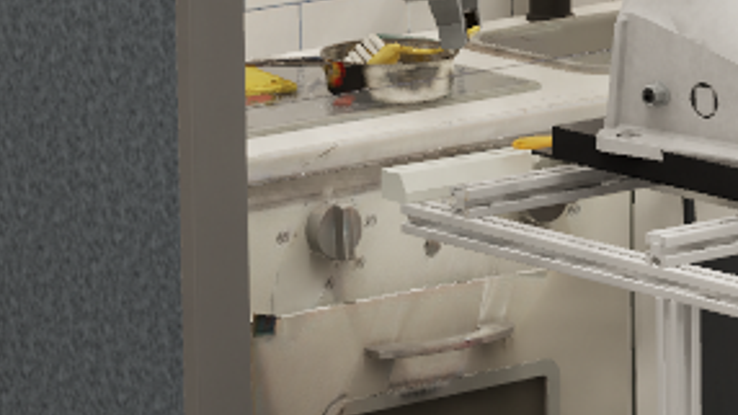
- Can you tell how far the point at (132, 228) is from the camera?
- That's 4.13 meters.
- Guess how far the point at (292, 369) is from the lens.
- Maybe 4.33 meters.
- What is the depth value of the oven knob located at (341, 217)?
- Maybe 4.31 meters.
- How far off is the point at (367, 331) from whoever took this picture?
- I'd estimate 4.36 meters.
- distance the oven knob located at (341, 217) and the point at (543, 171)
- About 0.18 meters, straight-line.
- How far is the point at (16, 145) from me, looking through this camera?
- 4.22 meters or so.
- I'd like the distance from the camera to the point at (538, 145).
- Somewhere near 4.26 meters.
